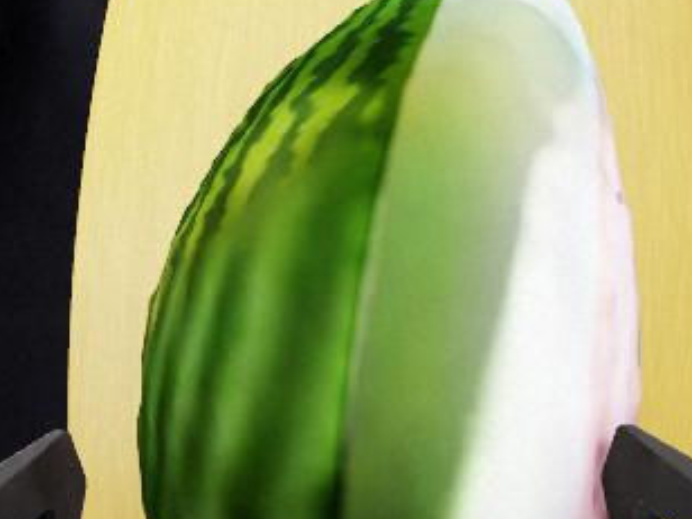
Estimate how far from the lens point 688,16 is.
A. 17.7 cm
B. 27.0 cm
B
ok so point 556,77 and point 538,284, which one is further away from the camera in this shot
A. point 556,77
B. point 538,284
A
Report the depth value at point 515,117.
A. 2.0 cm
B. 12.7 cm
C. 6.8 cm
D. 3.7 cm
B
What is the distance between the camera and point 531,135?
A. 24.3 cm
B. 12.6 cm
B
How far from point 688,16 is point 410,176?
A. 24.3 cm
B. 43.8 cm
A
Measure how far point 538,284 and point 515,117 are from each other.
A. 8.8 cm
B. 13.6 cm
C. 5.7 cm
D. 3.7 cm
D
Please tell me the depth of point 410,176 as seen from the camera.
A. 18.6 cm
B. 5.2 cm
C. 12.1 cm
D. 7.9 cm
C
